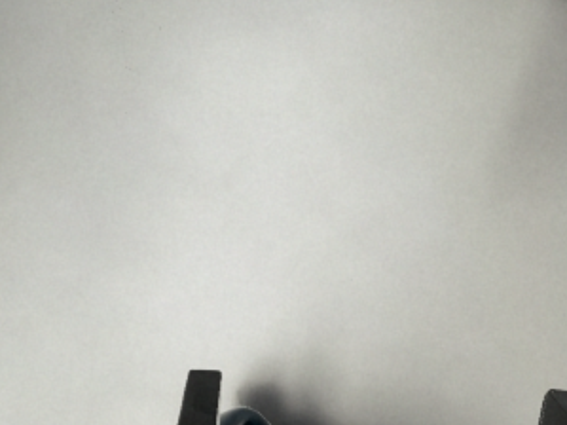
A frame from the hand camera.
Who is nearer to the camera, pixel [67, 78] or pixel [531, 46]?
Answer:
Pixel [531, 46]
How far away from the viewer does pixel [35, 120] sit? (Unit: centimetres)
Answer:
Roughly 34.6 cm
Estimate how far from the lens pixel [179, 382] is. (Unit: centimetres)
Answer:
Roughly 36.8 cm
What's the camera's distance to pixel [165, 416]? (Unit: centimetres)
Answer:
Roughly 37.7 cm
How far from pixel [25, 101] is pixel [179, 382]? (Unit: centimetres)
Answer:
Roughly 15.0 cm
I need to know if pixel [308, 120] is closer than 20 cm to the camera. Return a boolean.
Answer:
False
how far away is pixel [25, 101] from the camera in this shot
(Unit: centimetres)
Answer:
Roughly 34.4 cm
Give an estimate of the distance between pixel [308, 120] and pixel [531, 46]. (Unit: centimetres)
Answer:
Roughly 8.8 cm
